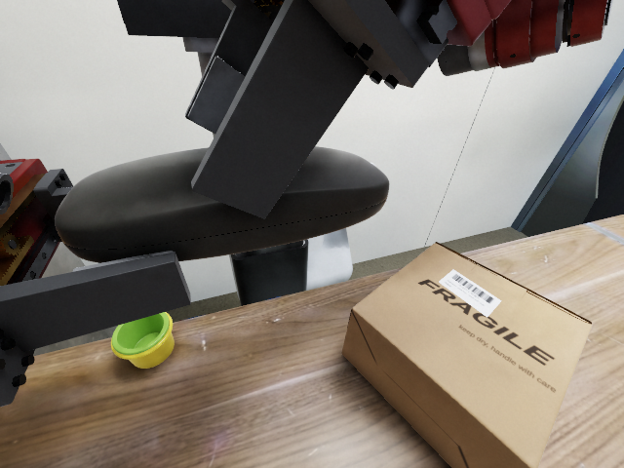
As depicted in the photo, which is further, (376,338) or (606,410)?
(606,410)

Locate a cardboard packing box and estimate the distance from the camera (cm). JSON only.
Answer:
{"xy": [438, 359], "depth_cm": 20.8}

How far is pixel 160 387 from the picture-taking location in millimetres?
263

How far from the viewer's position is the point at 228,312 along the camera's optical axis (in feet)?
1.098

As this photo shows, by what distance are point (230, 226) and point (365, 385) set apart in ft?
0.784

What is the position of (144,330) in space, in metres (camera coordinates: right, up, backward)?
(-0.186, -0.107, -0.296)

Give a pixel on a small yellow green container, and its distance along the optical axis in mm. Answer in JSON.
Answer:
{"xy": [144, 359], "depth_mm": 264}

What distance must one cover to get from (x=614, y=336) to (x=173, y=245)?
19.71 inches

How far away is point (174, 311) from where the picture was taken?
133.2 centimetres

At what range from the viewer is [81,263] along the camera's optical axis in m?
1.044

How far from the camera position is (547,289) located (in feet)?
1.273

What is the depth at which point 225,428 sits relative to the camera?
0.784 ft

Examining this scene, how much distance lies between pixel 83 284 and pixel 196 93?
11.0 cm

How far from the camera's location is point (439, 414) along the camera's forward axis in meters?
0.206

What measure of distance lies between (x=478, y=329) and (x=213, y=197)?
0.801 ft

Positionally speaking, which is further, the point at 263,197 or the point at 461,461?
the point at 461,461

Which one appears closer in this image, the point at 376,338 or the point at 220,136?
the point at 220,136

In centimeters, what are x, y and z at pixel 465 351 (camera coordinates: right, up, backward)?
(12.3, -9.4, -21.3)

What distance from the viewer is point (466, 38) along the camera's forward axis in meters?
0.064
